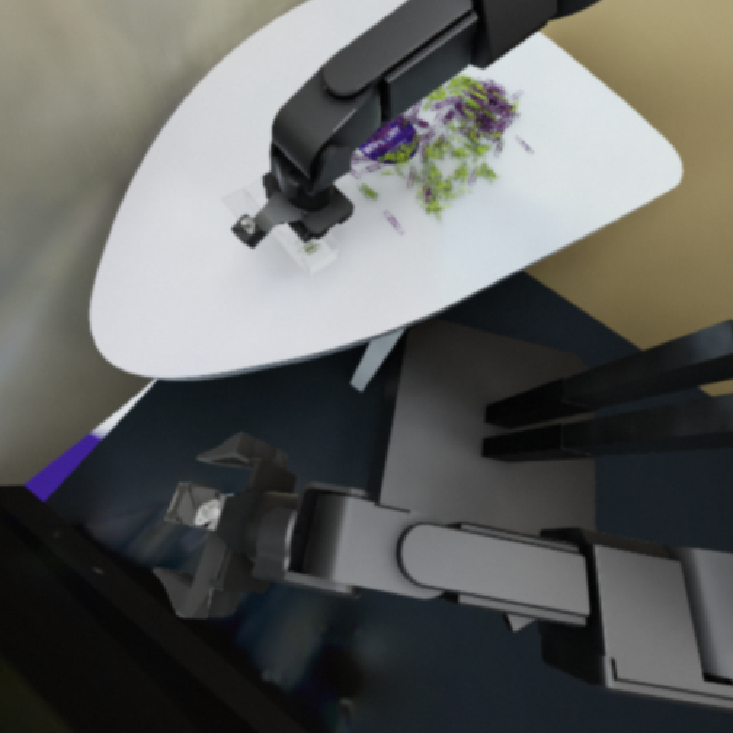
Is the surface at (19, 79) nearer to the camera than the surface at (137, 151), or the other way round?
the surface at (19, 79)
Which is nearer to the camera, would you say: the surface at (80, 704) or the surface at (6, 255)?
the surface at (6, 255)
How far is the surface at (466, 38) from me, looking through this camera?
35.4 centimeters
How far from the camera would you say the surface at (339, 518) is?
30.9 centimeters
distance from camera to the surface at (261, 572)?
31.2 centimeters
